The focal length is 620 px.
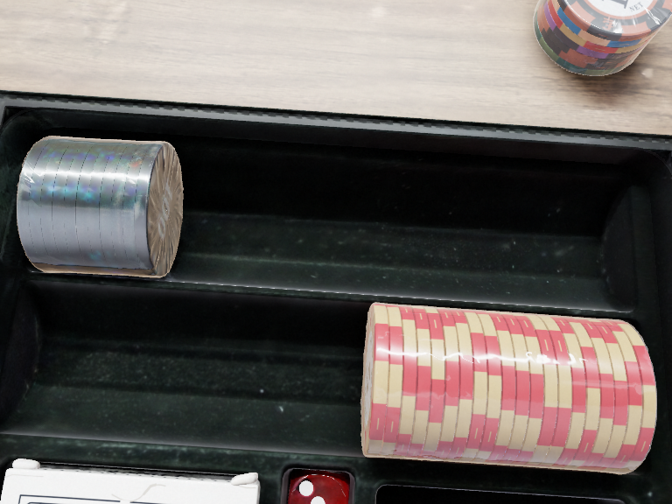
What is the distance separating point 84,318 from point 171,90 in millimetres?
85

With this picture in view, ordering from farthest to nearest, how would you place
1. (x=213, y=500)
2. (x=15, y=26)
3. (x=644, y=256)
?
(x=15, y=26)
(x=644, y=256)
(x=213, y=500)

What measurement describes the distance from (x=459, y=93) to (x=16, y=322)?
160mm

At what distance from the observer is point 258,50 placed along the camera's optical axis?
222 mm

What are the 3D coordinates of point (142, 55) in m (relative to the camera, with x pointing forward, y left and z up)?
(0.220, 0.069, 0.070)

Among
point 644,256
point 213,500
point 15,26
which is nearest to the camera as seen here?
point 213,500

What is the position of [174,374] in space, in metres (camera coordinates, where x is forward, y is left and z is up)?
(0.184, 0.048, -0.037)

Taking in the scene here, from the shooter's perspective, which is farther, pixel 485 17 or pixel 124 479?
pixel 485 17

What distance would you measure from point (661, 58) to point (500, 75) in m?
0.060

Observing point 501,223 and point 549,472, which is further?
point 501,223

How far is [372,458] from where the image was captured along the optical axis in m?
0.163

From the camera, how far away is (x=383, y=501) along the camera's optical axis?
0.581 feet

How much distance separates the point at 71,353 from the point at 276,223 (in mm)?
73

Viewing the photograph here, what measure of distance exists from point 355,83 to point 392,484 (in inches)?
5.27

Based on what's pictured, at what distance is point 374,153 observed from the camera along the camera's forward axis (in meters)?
0.186

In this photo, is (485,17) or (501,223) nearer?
(501,223)

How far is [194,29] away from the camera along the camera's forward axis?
0.733 ft

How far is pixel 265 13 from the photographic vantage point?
0.226 meters

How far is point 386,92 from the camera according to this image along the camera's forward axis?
219mm

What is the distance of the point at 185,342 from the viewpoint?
18.6 centimetres

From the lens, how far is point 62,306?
7.20 inches

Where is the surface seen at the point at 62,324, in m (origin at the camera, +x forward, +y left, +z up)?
(0.185, 0.082, -0.022)

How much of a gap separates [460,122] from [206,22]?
105 millimetres
